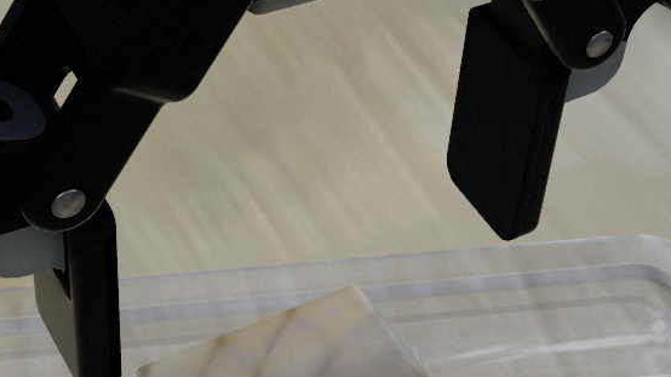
Which is the more faraway one, point (348, 203) or point (452, 135)?

point (348, 203)

Give me the direct distance from point (72, 161) to point (348, 203). Answer in centimeters. Round it.

28 cm

Tell me how far into the scene point (35, 177) sits, measured from the camera. Answer in centimeters. Round it.

21 cm

What is the depth value of point (523, 45)? Answer in centimeters. Round it.

26 cm

